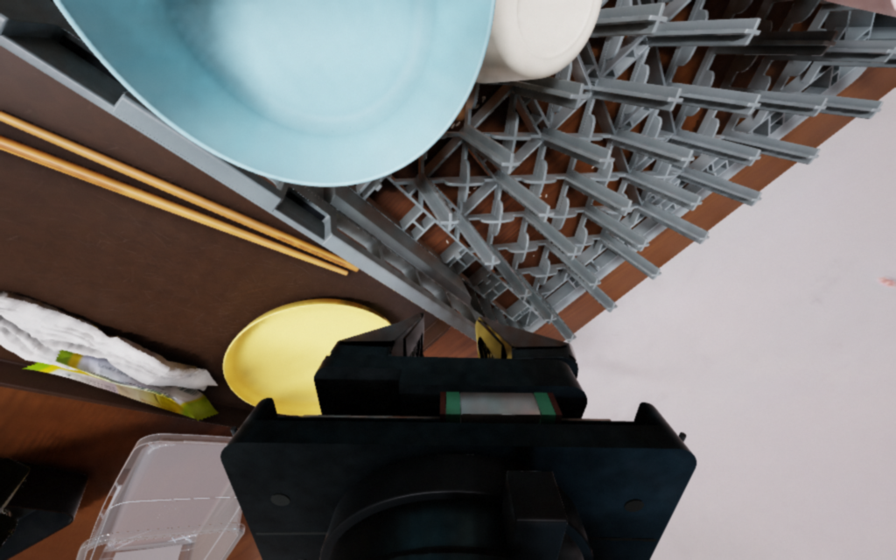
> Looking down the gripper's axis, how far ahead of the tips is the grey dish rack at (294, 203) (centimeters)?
3.6 centimetres.
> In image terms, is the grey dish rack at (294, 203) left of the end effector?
yes
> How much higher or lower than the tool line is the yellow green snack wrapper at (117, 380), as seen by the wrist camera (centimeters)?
Around 9.9 centimetres down, I think.
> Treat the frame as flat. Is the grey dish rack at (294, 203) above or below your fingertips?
The grey dish rack at (294, 203) appears above the fingertips in the frame.
